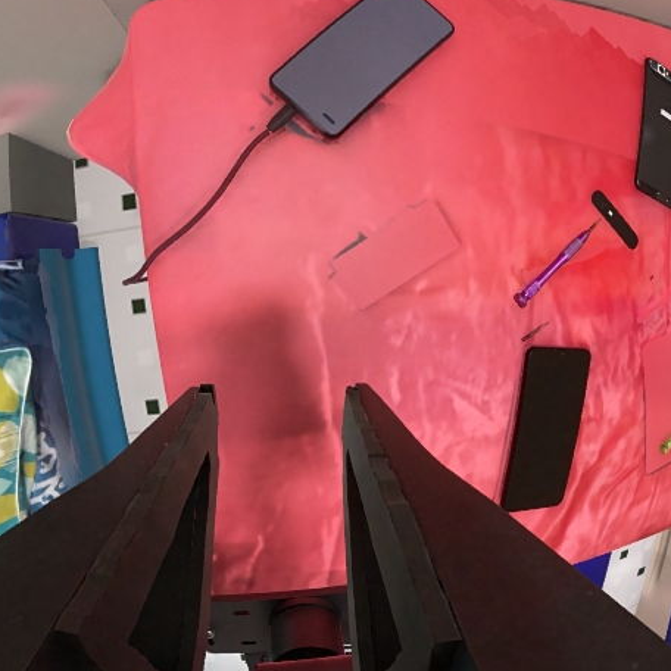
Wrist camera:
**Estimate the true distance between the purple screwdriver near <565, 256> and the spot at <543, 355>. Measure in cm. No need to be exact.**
Best guess: 9 cm.

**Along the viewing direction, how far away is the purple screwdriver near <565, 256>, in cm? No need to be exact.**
Roughly 38 cm from the viewpoint.

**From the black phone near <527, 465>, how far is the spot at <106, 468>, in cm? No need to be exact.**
Close to 42 cm.

